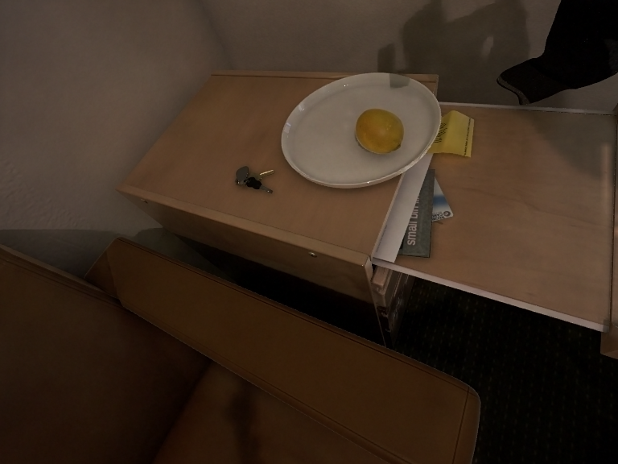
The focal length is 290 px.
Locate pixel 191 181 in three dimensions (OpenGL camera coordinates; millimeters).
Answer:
(-225, 96, -563)

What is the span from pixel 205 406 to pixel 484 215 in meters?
0.653

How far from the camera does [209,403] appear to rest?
24.99 inches

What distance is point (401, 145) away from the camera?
46.3cm

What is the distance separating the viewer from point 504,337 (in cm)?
91.8

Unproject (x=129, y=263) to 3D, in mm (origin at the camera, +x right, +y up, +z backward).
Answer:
(-341, -59, -561)

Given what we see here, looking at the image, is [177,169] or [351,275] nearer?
[351,275]

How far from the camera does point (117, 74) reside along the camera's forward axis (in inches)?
23.69

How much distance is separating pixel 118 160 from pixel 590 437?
1.340 meters

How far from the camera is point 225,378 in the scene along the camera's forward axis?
0.660 meters

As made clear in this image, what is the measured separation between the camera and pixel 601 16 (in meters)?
0.325

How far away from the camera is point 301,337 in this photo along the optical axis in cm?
39.9

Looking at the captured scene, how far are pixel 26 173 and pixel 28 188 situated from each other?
25 millimetres

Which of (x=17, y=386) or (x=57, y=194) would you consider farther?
(x=57, y=194)

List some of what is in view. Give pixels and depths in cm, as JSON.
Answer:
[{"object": "yellow lemon", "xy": [381, 131], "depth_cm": 41.5}, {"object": "dark grey packet", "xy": [414, 246], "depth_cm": 41.4}, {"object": "plastic card", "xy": [439, 207], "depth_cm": 43.7}]

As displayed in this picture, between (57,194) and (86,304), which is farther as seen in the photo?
(57,194)

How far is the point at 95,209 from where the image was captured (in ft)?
2.050

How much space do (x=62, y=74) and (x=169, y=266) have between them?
39.0 cm
